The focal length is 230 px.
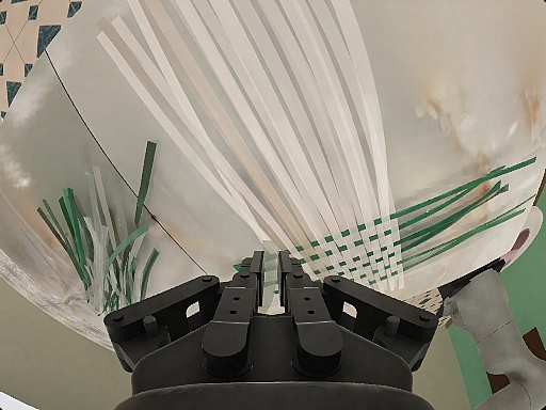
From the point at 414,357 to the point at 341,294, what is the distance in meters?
0.044

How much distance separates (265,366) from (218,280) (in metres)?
0.058

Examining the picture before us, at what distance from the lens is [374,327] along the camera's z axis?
8.1 cm

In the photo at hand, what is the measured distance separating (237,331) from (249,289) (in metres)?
0.030

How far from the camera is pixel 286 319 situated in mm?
78

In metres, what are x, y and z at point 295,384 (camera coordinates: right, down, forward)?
(0.003, 0.024, 0.025)

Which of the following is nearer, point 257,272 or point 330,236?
point 257,272

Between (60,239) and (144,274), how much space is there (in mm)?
158

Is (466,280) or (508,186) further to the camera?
(466,280)

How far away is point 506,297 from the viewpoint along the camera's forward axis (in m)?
0.320

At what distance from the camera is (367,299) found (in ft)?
0.285

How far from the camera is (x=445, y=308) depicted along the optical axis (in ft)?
1.467

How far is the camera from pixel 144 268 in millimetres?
296

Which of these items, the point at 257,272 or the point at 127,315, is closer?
the point at 127,315

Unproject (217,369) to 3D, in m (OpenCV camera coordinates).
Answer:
(-0.015, 0.043, 0.050)

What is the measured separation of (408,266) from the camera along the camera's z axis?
31.0 centimetres

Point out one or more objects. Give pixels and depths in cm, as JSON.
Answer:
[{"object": "translucent grey strip", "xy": [84, 160], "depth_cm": 18.6}, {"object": "translucent plastic strip", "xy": [100, 193], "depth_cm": 20.5}, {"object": "long green strip", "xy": [121, 278], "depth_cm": 28.9}]

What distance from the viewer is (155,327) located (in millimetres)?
70
